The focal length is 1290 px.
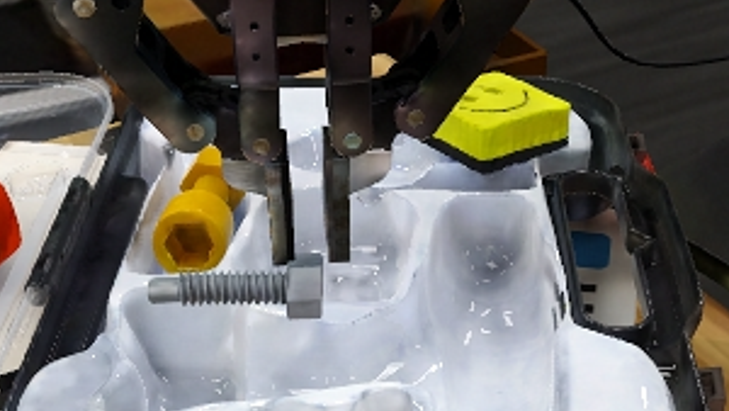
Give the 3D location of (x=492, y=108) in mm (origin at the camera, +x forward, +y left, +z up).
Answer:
(545, -54, 41)

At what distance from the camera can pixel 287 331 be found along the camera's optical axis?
0.452 metres

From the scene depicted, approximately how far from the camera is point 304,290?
38.3 centimetres

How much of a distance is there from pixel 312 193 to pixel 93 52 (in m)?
0.200

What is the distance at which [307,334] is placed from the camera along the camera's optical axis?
1.477 feet

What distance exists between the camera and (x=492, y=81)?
0.575 meters

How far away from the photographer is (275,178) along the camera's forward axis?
37.1 centimetres

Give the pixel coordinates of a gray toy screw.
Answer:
(302, 276)

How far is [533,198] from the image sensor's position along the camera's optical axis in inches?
20.28

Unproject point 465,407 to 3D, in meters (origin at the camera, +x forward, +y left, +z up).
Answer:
(0.458, -0.036, -0.071)

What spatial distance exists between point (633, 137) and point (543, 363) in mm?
146

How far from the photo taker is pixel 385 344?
0.467 metres

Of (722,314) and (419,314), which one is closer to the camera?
(419,314)

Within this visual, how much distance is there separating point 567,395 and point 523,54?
5.950 ft

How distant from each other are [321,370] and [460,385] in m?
0.052

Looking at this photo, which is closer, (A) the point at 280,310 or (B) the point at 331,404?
(B) the point at 331,404

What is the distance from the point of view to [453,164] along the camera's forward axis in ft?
1.796

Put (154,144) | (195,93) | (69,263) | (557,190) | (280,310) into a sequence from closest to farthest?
1. (195,93)
2. (280,310)
3. (69,263)
4. (557,190)
5. (154,144)
